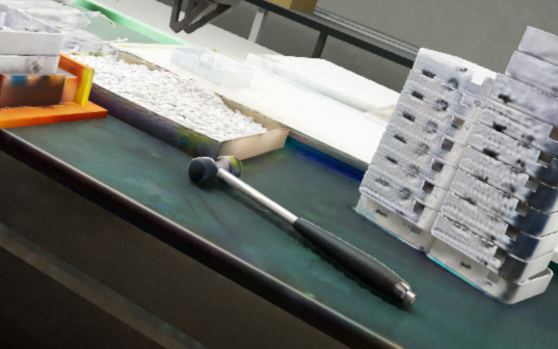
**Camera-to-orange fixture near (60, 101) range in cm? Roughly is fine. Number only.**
73

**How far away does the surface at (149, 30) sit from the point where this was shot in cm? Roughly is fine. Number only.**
135

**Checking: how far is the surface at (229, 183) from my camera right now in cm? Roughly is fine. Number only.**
67

